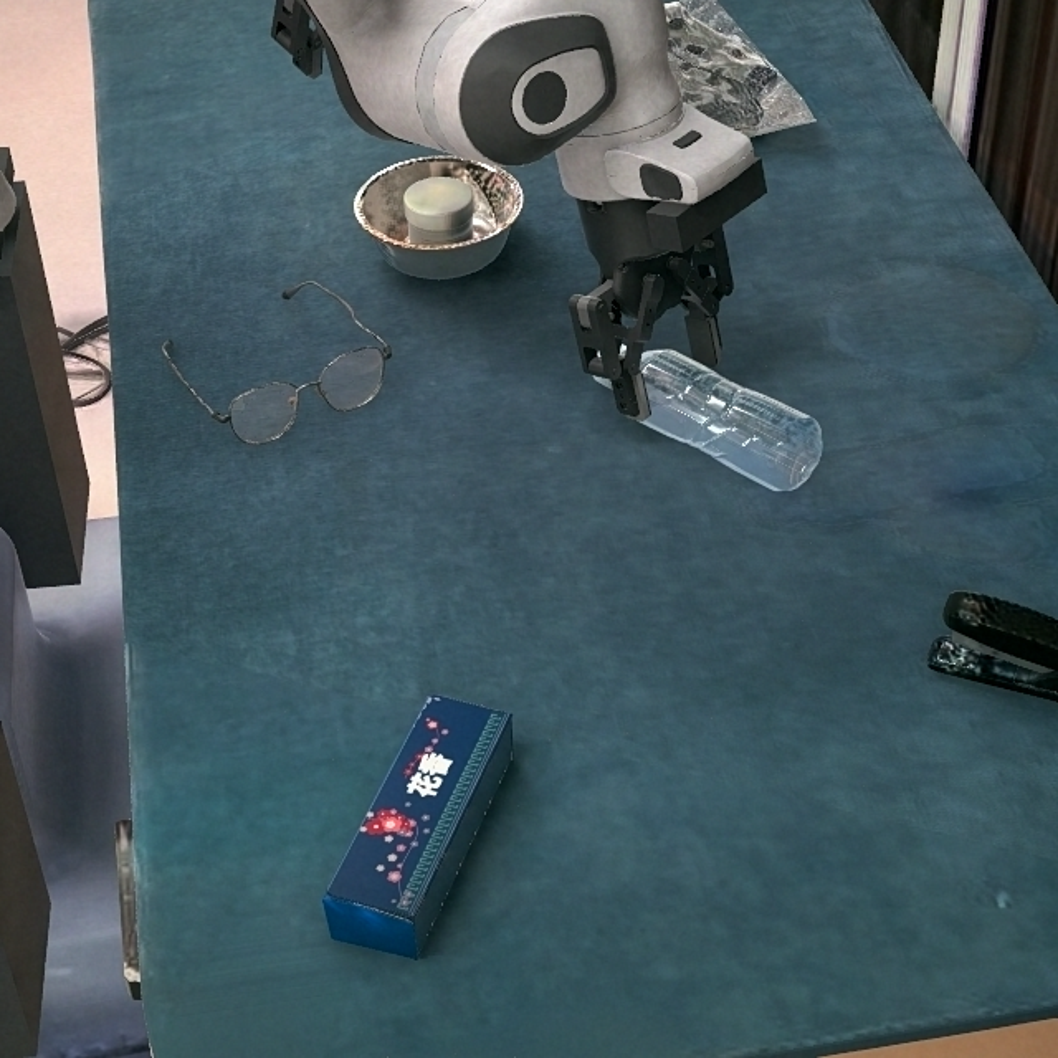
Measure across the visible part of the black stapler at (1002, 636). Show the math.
Physical span: about 5.5 cm
Edge pixels: (990, 685), (1011, 601)
Span in the image = sqrt((1011 - 990)^2 + (685 - 601)^2) = 87 px
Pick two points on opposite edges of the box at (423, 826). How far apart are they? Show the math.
Physical span: about 6.4 cm
Edge pixels: (372, 802), (469, 848)
Span in the image = sqrt((469 - 372)^2 + (848 - 802)^2) = 107 px
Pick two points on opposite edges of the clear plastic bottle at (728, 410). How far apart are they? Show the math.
Physical span: about 5.3 cm
Edge pixels: (707, 453), (741, 385)
Span in the image = sqrt((741 - 707)^2 + (453 - 385)^2) = 76 px
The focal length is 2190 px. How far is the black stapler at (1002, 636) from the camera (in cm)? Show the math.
Distance = focal length * physical span / span in the image = 2190 * 5.5 / 87 = 138.4 cm
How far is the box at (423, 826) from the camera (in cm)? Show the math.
Distance = focal length * physical span / span in the image = 2190 * 6.4 / 107 = 131.0 cm
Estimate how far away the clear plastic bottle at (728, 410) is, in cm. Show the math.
Distance = focal length * physical span / span in the image = 2190 * 5.3 / 76 = 152.7 cm
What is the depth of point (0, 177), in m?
1.752
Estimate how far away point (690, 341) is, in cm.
155.7
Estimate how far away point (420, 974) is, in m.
1.206
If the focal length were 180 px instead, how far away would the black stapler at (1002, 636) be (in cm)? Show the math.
Distance = focal length * physical span / span in the image = 180 * 5.5 / 87 = 11.4 cm
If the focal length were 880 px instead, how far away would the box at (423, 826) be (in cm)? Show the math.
Distance = focal length * physical span / span in the image = 880 * 6.4 / 107 = 52.6 cm
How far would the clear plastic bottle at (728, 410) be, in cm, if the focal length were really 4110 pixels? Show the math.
Distance = focal length * physical span / span in the image = 4110 * 5.3 / 76 = 286.6 cm
